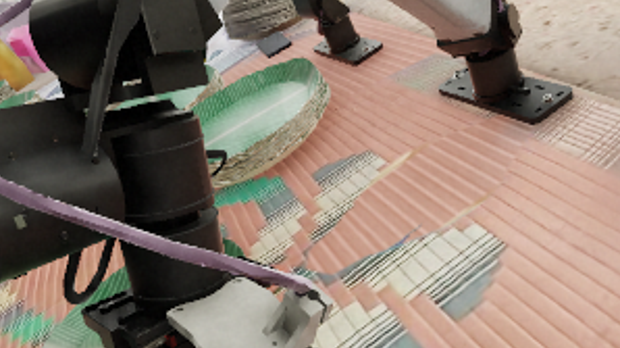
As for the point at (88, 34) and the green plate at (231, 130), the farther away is the green plate at (231, 130).
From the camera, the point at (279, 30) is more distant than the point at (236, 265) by 123 centimeters.
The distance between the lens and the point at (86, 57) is 27 centimeters.
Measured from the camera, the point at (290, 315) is 27 centimeters away.
